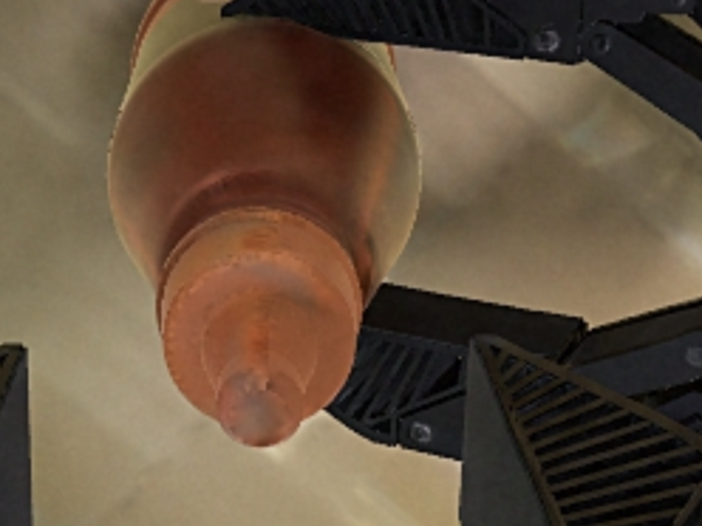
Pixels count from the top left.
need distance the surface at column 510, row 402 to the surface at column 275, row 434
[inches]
1.4
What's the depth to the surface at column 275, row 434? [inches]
7.9
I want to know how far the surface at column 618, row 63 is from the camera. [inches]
10.7
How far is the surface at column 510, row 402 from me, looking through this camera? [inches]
7.1
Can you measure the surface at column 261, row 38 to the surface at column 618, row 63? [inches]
2.6
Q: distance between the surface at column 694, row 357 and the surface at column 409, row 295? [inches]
2.6
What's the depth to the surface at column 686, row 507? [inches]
6.2
